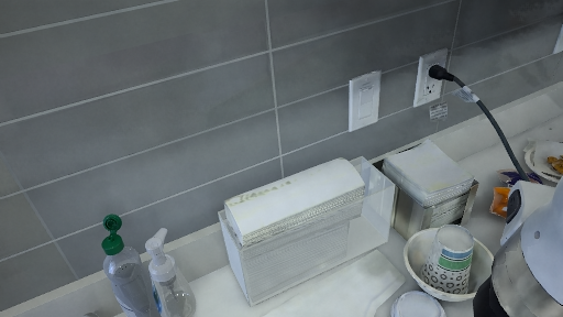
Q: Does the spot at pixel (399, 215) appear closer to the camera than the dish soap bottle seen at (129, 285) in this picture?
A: no
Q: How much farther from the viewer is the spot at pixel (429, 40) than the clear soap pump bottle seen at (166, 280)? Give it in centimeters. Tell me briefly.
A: It's 12.2 centimeters farther away.
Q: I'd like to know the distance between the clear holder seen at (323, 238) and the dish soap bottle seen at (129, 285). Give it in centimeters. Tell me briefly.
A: Approximately 33.1 centimeters.
